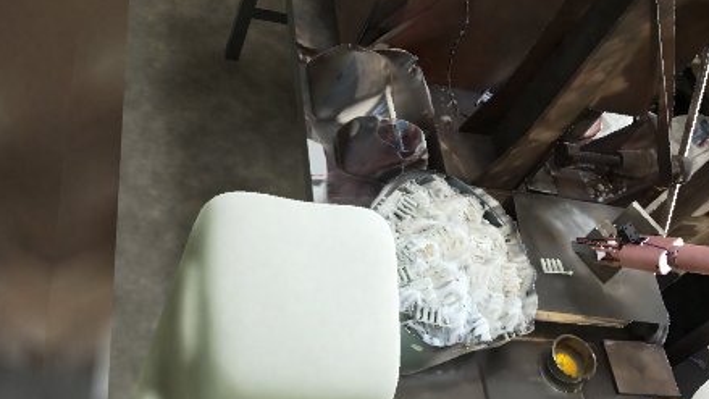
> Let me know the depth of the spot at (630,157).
1.8 meters
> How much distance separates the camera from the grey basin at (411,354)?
1.4 meters
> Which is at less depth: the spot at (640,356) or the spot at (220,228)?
the spot at (220,228)
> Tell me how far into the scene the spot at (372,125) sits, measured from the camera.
1.7 meters
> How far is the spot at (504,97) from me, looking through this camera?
1.7 meters
